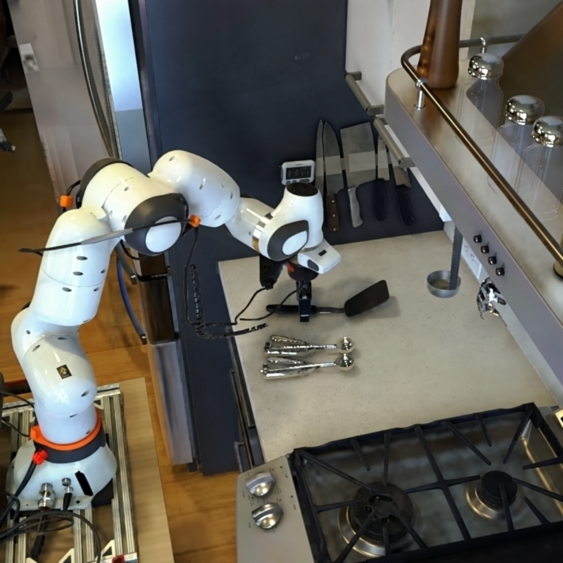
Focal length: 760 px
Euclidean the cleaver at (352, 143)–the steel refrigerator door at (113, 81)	0.6 meters
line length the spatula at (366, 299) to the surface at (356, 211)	0.3 meters
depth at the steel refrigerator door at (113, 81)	1.7 meters
